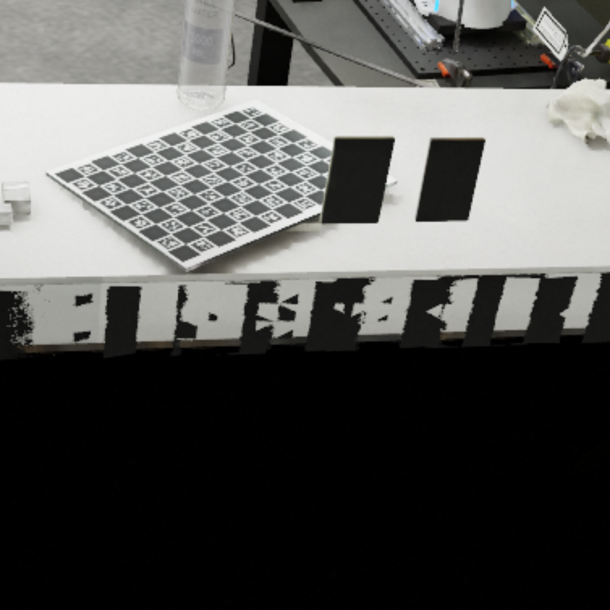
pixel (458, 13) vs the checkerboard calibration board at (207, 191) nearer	checkerboard calibration board at (207, 191)
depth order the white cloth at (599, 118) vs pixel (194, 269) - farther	white cloth at (599, 118)
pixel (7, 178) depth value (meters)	2.11
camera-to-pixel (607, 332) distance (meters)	2.00
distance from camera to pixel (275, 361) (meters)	1.93
